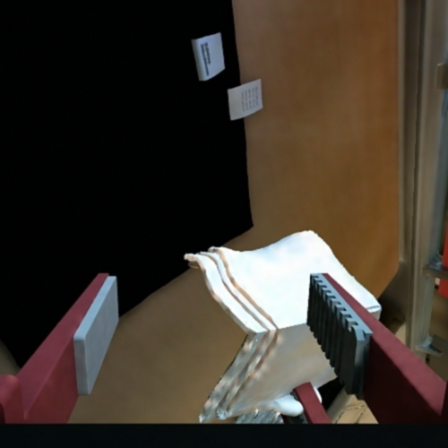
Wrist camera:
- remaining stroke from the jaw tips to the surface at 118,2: 19.3 centimetres
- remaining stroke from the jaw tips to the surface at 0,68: 14.8 centimetres
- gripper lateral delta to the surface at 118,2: Left 6.6 centimetres
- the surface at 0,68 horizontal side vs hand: Left
